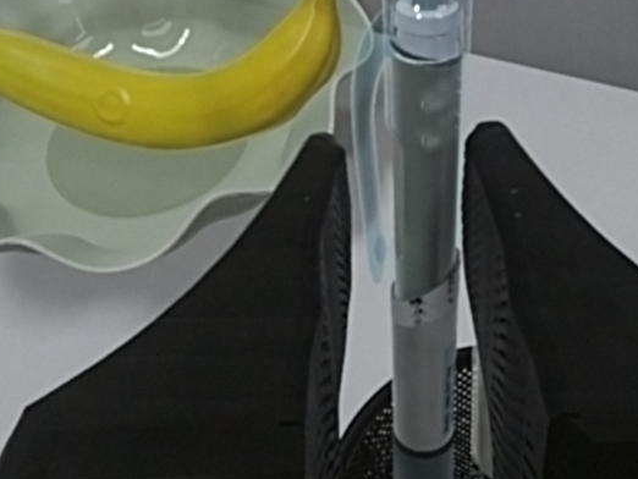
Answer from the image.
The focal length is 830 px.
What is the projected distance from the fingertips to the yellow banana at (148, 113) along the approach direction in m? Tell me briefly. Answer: Estimated 0.21 m.
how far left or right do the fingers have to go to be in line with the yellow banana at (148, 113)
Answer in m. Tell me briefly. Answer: 0.11 m left, approximately.
